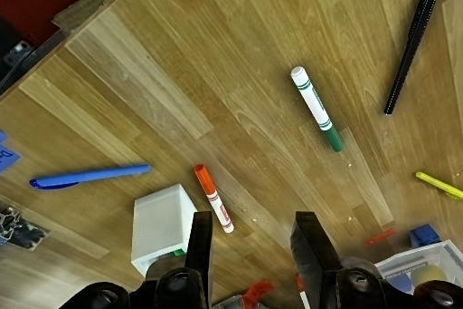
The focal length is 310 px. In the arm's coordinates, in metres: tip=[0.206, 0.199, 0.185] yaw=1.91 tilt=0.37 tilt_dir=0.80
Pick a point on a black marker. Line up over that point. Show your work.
Black marker: at (392, 99)
Where the gripper would land: (195, 41)
Error right in the picture ≈ 0.233 m
Error up in the picture ≈ -0.078 m
Picture right, in the arm's axes = (cos(yaw), sin(yaw)) = (cos(1.91), sin(1.91)) = (-0.333, 0.943)
Picture up, in the arm's axes = (-sin(yaw), cos(yaw)) = (-0.943, -0.333)
Move = error right · picture right + error up · picture up = 0.233 · (-0.333, 0.943) + (-0.078) · (-0.943, -0.333) = (-0.004, 0.246) m
Target = tip + move = (0.206, 0.199) + (-0.004, 0.246) = (0.202, 0.445) m
Distance to move = √((-0.004)² + 0.246²) = 0.246 m
Lined up to begin with (within 0.02 m)? 0.246 ≥ 0.02, so no
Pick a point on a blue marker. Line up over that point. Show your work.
Blue marker: at (118, 170)
Where the gripper would land: (195, 41)
Error right in the picture ≈ -0.102 m
Error up in the picture ≈ -0.145 m
Picture right, in the arm's axes = (cos(yaw), sin(yaw)) = (cos(1.91), sin(1.91)) = (-0.333, 0.943)
Picture up, in the arm's axes = (-sin(yaw), cos(yaw)) = (-0.943, -0.333)
Move = error right · picture right + error up · picture up = -0.102 · (-0.333, 0.943) + (-0.145) · (-0.943, -0.333) = (0.171, -0.048) m
Target = tip + move = (0.206, 0.199) + (0.171, -0.048) = (0.377, 0.151) m
Distance to move = √(0.171² + (-0.048)²) = 0.178 m
Lined up to begin with (within 0.02 m)? 0.178 ≥ 0.02, so no
